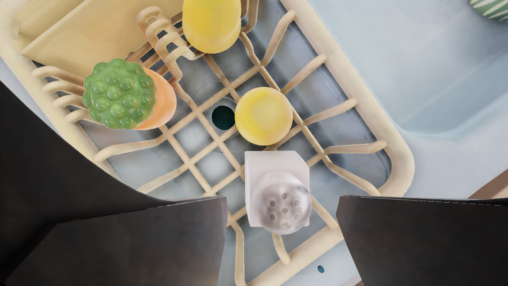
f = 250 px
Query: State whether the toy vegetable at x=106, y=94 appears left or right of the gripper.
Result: left
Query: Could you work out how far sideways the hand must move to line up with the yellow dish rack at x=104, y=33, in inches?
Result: 3.6 inches to the left
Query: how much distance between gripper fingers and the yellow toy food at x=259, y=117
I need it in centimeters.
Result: 4.8 centimeters
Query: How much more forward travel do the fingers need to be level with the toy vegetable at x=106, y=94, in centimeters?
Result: 2.6 centimeters
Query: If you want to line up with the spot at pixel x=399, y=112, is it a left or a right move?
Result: right
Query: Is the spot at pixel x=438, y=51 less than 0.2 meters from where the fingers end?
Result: yes
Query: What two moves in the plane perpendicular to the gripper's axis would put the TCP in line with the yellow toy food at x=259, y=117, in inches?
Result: 0.4 inches to the left / 0.8 inches up
